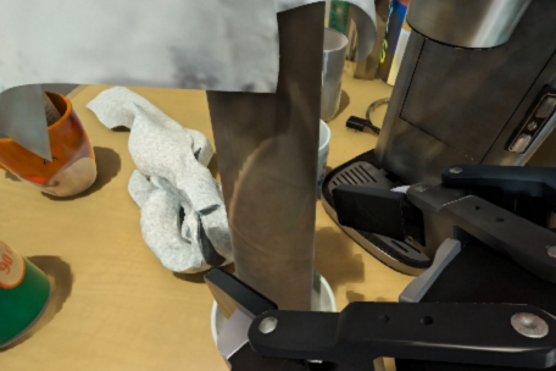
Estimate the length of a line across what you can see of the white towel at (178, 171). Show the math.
True size ~ 10.2 cm
Edge pixels: (129, 193), (210, 157)
Size in pixels = sqrt((210 - 129)**2 + (193 - 157)**2) = 89 px
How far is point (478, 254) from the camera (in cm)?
8.9
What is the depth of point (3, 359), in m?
0.247
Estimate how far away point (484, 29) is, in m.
0.175
